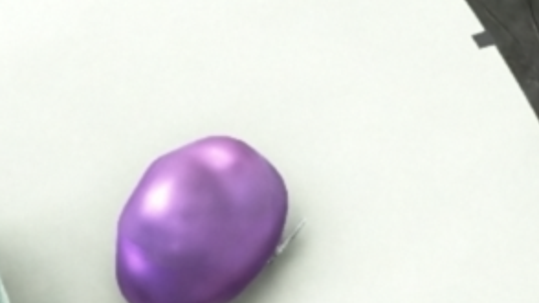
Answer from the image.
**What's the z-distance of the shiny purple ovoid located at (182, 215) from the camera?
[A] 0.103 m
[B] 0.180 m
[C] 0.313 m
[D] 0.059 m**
B

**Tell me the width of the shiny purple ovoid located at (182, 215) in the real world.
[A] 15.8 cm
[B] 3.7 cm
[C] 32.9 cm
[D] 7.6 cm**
D

